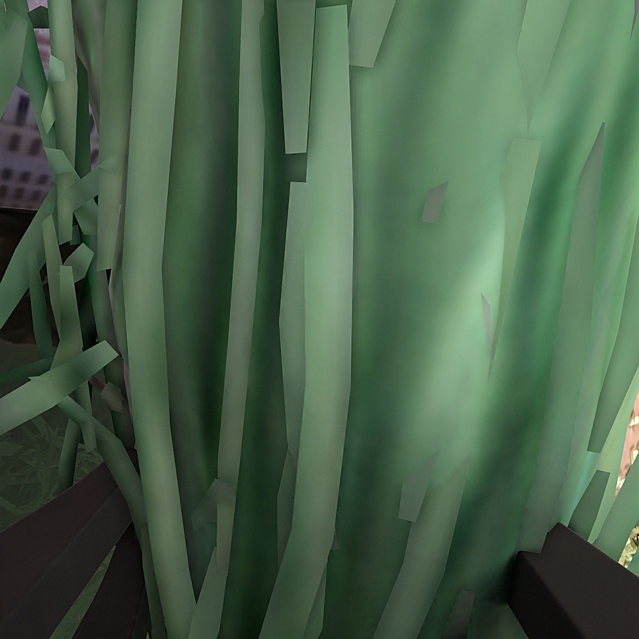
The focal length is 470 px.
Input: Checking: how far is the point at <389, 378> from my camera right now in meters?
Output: 0.050 metres
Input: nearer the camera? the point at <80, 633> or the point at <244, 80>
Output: the point at <244, 80>
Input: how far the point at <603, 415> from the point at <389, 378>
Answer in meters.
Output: 0.039 metres
